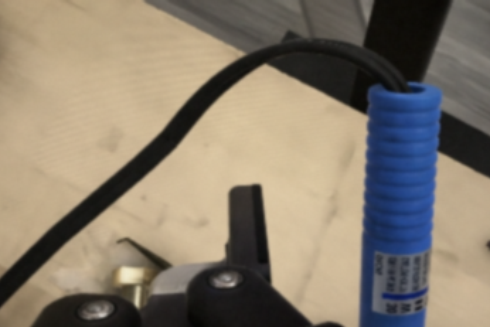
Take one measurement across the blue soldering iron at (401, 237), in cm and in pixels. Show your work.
Physical size ≈ 1.7 cm
Edges: (361, 235), (431, 239)
Apparent size = √((431 − 361)² + (239 − 235)²) = 70 px
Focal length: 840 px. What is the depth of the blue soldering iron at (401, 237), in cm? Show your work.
Distance from the camera = focal length × physical size ÷ apparent size = 840 × 1.7 ÷ 70 = 20.4 cm
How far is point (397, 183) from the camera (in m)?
0.190
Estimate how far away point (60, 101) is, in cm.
37.5
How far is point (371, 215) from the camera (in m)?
0.197
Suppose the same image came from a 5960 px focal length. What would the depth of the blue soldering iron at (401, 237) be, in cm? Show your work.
Distance from the camera = focal length × physical size ÷ apparent size = 5960 × 1.7 ÷ 70 = 144.7 cm
